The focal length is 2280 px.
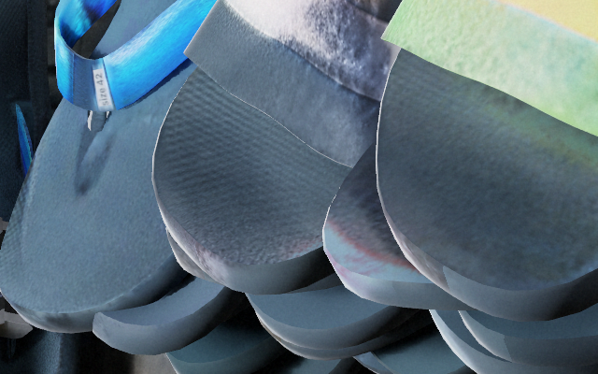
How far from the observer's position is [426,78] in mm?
713

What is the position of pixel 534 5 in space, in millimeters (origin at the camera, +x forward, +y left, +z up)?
(666, -69, 53)

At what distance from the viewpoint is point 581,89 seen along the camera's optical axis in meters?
0.654

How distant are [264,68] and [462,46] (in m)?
0.123

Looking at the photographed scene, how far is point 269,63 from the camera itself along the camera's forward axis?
783mm

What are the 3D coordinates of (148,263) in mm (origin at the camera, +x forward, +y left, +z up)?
(893, 59, -30)

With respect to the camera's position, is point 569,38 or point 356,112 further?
point 356,112

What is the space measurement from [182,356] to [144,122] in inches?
3.92

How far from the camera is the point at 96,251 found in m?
0.914

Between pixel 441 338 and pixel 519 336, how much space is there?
0.533ft

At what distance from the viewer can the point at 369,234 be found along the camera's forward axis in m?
0.704

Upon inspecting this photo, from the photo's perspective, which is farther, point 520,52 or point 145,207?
point 145,207

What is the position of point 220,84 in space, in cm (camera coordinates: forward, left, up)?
(79.3, 2.7, 3.6)

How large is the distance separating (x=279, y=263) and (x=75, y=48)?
1.760ft

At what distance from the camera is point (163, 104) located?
3.003ft

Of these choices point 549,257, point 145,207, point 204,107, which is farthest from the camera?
point 145,207

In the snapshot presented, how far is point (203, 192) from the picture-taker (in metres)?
0.788

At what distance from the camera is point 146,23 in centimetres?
93.6

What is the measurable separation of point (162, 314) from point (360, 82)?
0.170 meters

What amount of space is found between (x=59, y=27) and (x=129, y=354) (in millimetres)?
285

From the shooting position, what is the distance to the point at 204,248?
76.2 centimetres

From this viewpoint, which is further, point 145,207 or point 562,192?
point 145,207

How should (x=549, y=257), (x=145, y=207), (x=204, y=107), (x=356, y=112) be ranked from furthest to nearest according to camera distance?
(x=145, y=207), (x=204, y=107), (x=356, y=112), (x=549, y=257)
